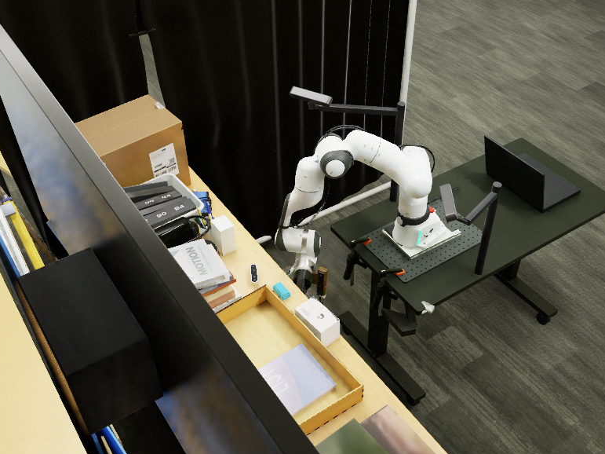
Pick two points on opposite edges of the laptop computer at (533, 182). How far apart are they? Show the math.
True size ~ 40.4 cm
Edges: (485, 151), (563, 202)
Size in pixels = sqrt((563 - 485)**2 + (202 - 151)**2) = 93 px
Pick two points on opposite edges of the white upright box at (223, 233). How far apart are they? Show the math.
True size ~ 14.4 cm
Edges: (221, 216), (226, 254)
Size in pixels = sqrt((226 - 221)**2 + (254 - 216)**2) = 38 px
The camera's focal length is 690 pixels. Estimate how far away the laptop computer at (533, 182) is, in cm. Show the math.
Depth = focal length * true size / size in pixels = 690 * 40.4 / 93 = 299.7 cm
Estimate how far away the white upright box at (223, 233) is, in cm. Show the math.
Depth = focal length * true size / size in pixels = 690 * 14.4 / 38 = 261.5 cm
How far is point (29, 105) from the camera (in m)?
1.416
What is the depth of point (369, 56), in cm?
375.5
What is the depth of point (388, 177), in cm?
437.5
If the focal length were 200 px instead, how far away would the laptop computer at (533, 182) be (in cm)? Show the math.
Depth = focal length * true size / size in pixels = 200 * 40.4 / 93 = 86.9 cm
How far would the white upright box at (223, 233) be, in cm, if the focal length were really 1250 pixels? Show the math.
Depth = focal length * true size / size in pixels = 1250 * 14.4 / 38 = 473.7 cm
